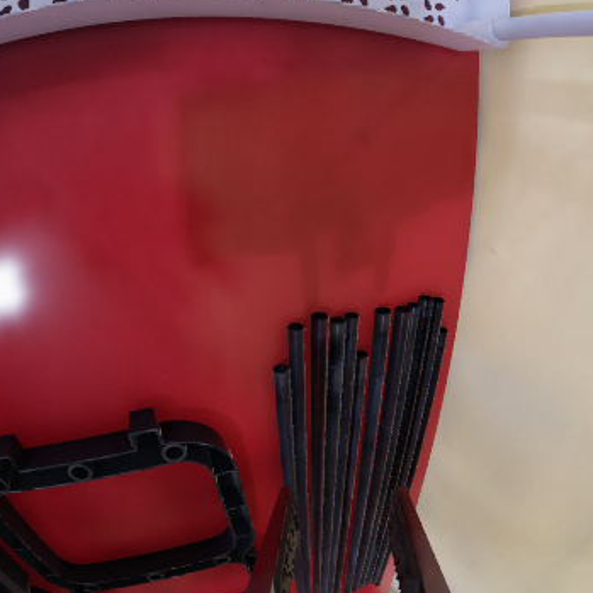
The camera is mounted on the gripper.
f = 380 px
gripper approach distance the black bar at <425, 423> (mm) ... 200
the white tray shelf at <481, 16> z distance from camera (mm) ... 202
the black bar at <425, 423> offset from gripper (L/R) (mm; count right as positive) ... 83
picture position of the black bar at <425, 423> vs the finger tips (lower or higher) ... higher
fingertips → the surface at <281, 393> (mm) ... 116
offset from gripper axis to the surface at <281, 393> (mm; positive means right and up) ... (-39, 15)
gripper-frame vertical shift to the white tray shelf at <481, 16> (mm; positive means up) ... 275
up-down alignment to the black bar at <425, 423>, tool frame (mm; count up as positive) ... -50
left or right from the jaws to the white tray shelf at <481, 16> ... right
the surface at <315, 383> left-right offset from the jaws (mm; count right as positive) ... -17
